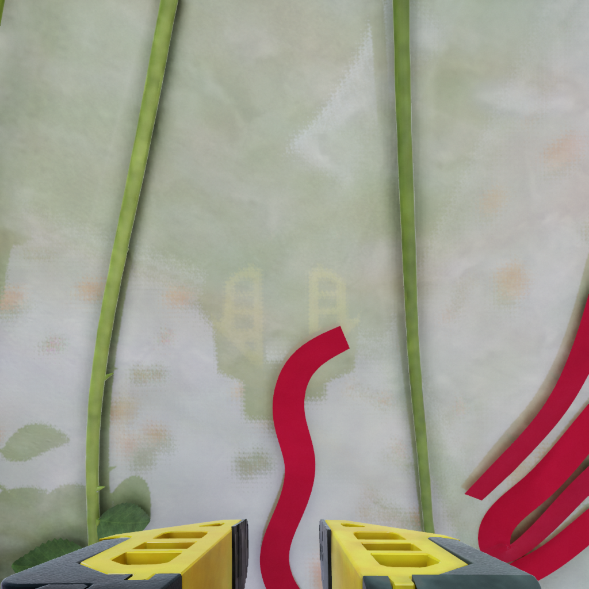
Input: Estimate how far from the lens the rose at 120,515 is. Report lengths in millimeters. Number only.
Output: 176
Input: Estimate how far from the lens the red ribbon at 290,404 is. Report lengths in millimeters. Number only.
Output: 168
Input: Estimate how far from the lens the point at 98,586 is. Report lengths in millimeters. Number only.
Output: 62
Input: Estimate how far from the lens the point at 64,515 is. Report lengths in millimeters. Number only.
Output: 184
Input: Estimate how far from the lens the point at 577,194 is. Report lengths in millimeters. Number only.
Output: 149
